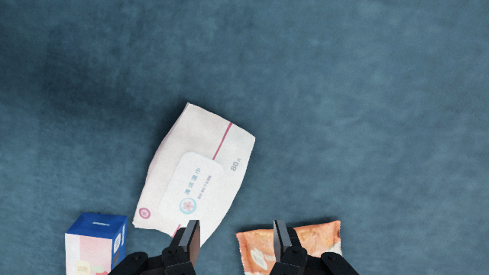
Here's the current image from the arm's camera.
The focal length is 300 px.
### Which direction, left or right, aligns the end effector with the white wet wipe packet seen at (182,168)?
left

### What's the fingertip-to-target distance if the target is the spot at (345,32)? Answer in inches. Digits only.
9.6

### Along the gripper frame's vertical axis, how far is the white wet wipe packet seen at (182,168) from where the gripper points? Answer in inches. Digits only. Positive means down.
-0.4

